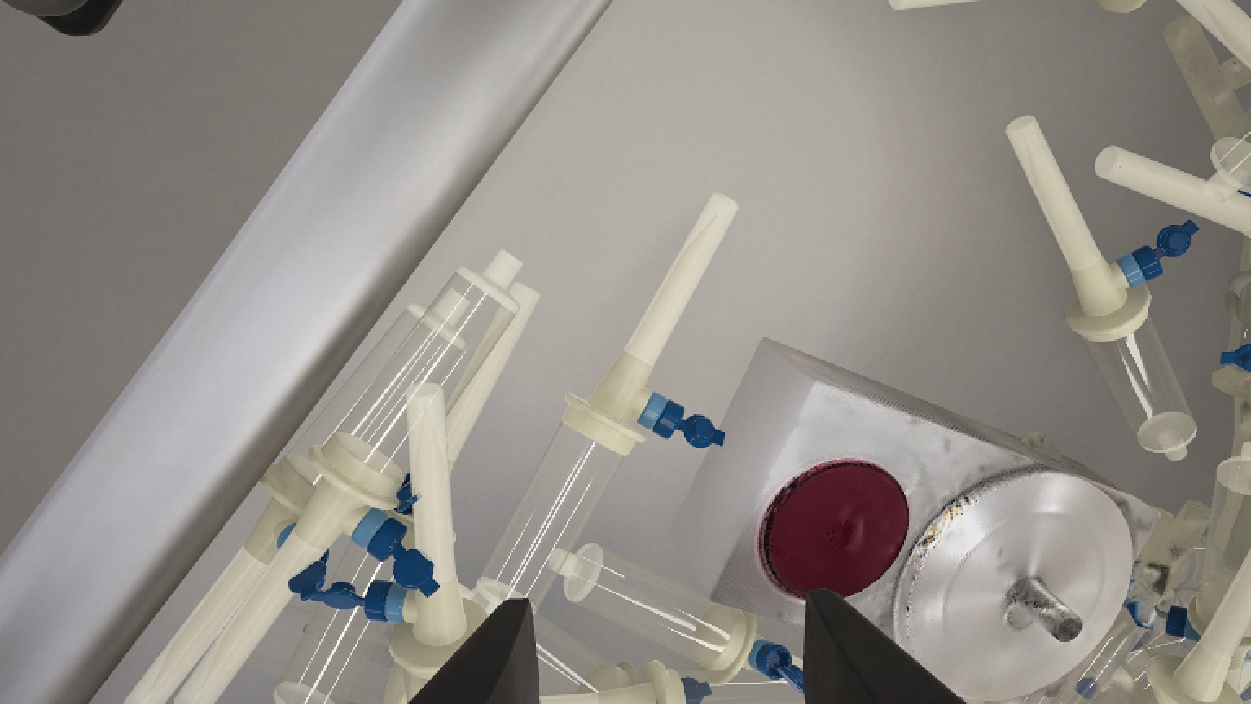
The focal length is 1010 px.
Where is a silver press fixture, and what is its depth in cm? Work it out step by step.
Position in the image: (989, 567)
Endpoints: (705, 455), (1115, 618)
Apparent size = √((1115 − 705)² + (618 − 455)²) = 441 px
True size ≈ 9.7 cm
Distance from the camera = focal length × true size ÷ apparent size = 1010 × 9.7 ÷ 441 = 22.2 cm
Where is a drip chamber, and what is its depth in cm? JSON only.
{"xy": [1100, 320], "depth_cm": 22.4}
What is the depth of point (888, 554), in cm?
20.3
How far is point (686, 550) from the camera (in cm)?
21.4
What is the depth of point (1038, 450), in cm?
23.0
